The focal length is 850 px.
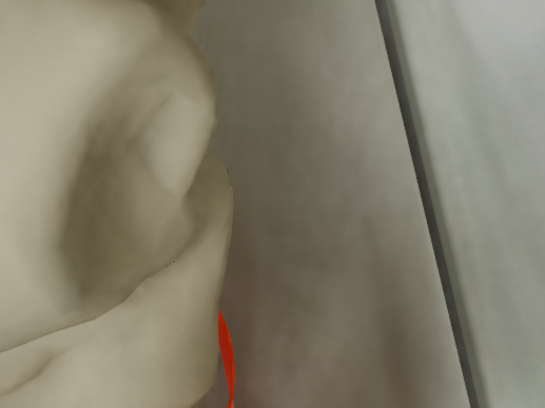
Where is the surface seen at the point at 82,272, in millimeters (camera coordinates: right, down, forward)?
(-39, 14, 175)

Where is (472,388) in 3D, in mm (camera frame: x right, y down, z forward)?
(117, 107, 489)

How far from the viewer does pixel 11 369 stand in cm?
25.0

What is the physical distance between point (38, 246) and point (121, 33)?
0.140ft

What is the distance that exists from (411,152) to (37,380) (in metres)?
0.369

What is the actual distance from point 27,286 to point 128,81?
0.043 meters

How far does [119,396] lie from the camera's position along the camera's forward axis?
264 mm

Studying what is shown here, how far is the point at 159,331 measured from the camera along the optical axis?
0.844 feet

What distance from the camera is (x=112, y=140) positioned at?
0.576ft

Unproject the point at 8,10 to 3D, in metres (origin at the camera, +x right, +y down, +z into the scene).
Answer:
(-0.050, -0.037, 0.165)

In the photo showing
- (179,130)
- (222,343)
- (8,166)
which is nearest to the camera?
(8,166)

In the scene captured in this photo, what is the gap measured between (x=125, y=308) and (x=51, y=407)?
0.053 metres

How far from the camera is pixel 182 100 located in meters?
0.185

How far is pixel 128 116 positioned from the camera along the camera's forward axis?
0.175 metres

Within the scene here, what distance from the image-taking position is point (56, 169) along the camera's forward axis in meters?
0.158

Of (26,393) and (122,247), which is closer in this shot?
(122,247)

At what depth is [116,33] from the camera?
161mm

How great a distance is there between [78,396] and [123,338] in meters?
0.029

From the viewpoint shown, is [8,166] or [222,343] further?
[222,343]

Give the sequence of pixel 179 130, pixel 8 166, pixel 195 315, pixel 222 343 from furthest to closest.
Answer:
pixel 222 343, pixel 195 315, pixel 179 130, pixel 8 166

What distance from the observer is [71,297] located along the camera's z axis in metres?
0.172

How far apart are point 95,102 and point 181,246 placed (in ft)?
0.215

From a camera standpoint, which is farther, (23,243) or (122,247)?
(122,247)
